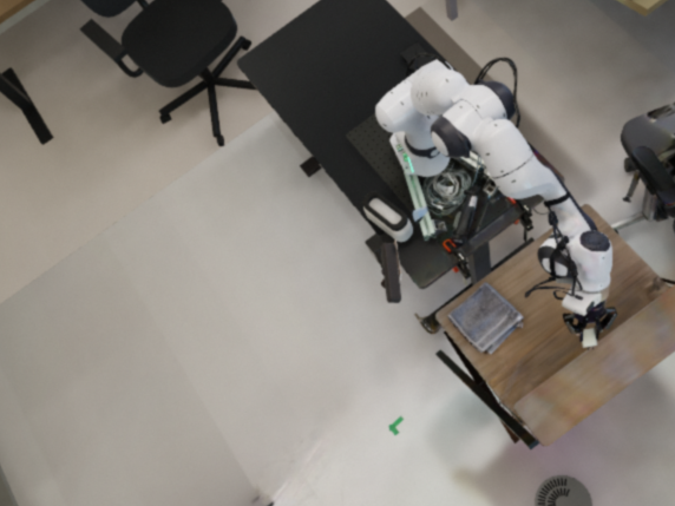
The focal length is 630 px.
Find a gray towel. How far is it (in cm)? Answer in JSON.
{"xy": [485, 332], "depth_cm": 198.8}
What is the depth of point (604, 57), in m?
3.036
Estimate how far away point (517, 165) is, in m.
1.448
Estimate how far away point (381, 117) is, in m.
1.761
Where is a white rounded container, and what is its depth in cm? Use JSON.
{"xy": [392, 218], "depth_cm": 202.9}
